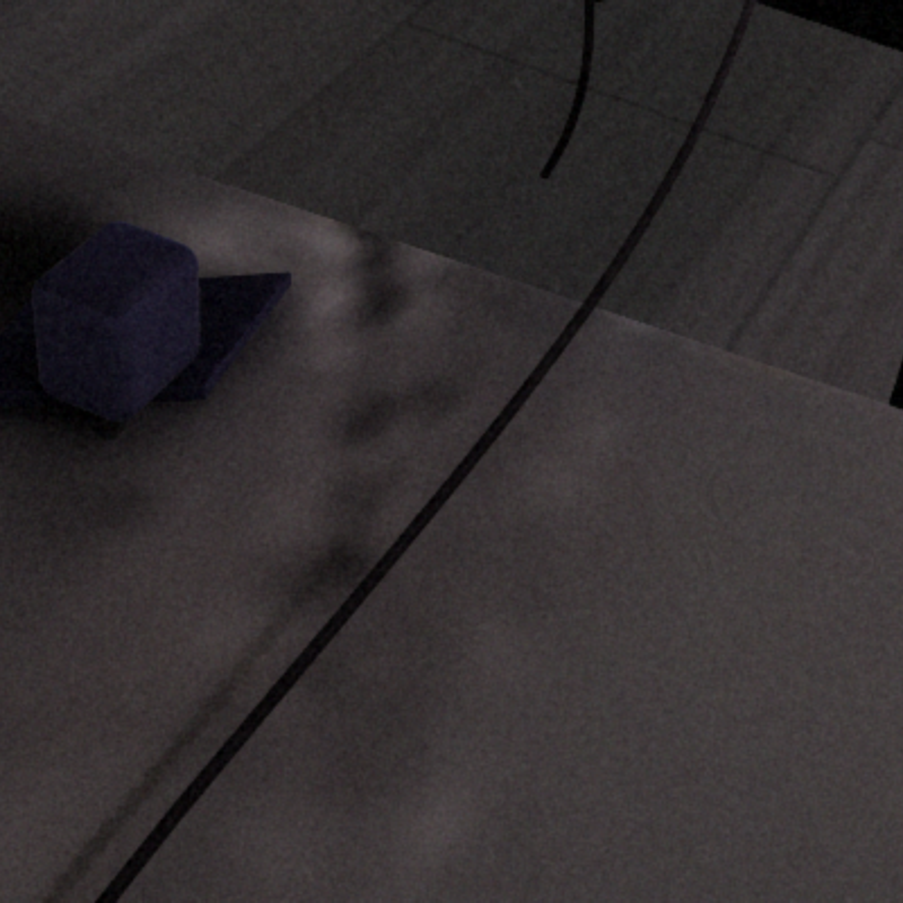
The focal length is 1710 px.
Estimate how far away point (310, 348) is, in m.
0.38
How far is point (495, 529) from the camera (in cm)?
34.9
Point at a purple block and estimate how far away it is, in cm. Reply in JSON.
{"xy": [134, 328], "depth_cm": 33.4}
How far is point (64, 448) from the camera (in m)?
0.35
